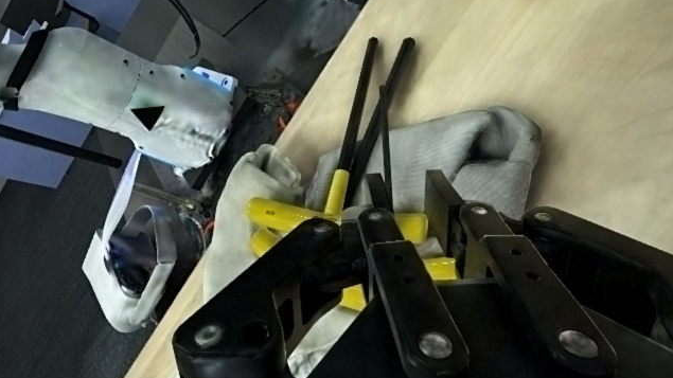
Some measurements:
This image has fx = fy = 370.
[request] Sideways distance, fingertips to the spot at (666, 99)?
[reply] Right by 5.7 inches.
[request] The spot at (481, 58): left or right of the hand?
[reply] Right.
[request] Does the direction the gripper faces take it within 2 inches of the small yellow wrench at pixel (382, 94)?
[reply] Yes.
[request] gripper pushed 5 inches where it points... still short of the small yellow wrench at pixel (382, 94)?
[reply] No.
[request] What depth would a depth sensor at the camera report for the spot at (481, 58)?
[reply] 10.5 inches.
[request] remaining TCP advance to the spot at (666, 99)?
[reply] 1.5 inches.
